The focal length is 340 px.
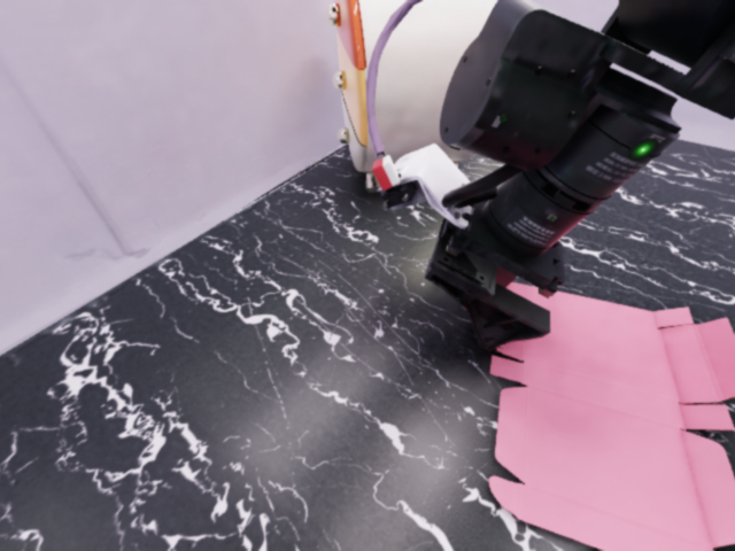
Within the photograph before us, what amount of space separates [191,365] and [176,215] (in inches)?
8.80

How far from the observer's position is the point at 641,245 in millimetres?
425

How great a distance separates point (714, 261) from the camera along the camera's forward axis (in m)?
0.402

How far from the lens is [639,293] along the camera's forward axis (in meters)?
0.373

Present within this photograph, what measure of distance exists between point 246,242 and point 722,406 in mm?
497

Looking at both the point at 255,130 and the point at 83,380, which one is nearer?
the point at 83,380

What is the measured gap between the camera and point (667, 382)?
0.300 metres

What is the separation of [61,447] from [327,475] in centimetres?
22.2

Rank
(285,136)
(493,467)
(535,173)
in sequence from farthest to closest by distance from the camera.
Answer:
(285,136) > (493,467) > (535,173)

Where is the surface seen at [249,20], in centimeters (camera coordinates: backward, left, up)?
(-44.0, 15.0, 32.6)

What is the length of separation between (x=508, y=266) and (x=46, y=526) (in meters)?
0.379

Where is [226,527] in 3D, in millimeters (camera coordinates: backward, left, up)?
(-242, 99, -177)

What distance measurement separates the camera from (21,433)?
11.50 inches

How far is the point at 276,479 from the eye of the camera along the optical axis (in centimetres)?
26.1

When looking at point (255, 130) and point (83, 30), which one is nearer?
point (83, 30)

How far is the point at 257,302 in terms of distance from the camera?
38.2 cm

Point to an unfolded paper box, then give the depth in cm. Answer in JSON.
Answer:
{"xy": [594, 390], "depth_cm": 29.7}

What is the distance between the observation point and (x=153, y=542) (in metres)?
0.237
